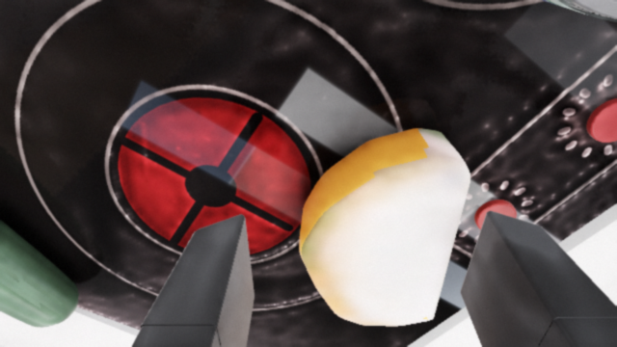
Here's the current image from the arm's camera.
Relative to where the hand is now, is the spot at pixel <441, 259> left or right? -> The spot at pixel <441, 259>? right.
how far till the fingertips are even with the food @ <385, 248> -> That'd be 0.7 centimeters.
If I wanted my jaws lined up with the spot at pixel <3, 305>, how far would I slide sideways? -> Probably 10.3 centimeters to the left.
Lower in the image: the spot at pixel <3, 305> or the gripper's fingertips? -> In the image, the spot at pixel <3, 305> appears lower than the gripper's fingertips.
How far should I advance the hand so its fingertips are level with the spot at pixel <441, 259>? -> Approximately 0.7 centimeters.
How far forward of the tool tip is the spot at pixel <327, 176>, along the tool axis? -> About 2.2 centimeters along the axis.
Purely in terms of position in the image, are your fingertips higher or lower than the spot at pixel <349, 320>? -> In the image, the fingertips appear higher than the spot at pixel <349, 320>.
